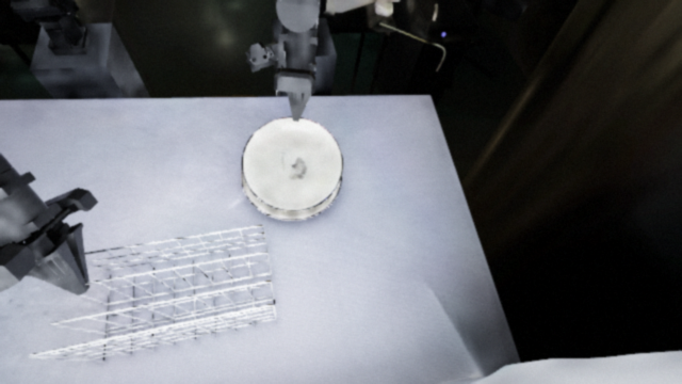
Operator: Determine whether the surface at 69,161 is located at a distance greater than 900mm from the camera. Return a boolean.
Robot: false
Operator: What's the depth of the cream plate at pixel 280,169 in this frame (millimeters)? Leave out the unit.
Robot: 615
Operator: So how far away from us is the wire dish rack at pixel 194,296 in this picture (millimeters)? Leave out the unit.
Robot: 396
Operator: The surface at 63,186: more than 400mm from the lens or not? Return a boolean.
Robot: true
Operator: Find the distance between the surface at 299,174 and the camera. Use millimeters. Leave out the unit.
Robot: 617
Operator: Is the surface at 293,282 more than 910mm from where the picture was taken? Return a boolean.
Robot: false
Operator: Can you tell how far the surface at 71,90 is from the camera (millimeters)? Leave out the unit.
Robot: 745
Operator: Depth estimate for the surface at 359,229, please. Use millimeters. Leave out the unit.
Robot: 603
